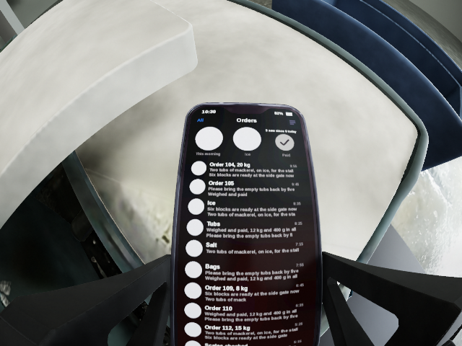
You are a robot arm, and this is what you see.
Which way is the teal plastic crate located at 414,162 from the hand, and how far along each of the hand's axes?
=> right 217 millimetres, up 39 millimetres, forward 98 millimetres
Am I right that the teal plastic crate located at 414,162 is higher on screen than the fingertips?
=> yes
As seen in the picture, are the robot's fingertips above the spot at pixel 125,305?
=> yes
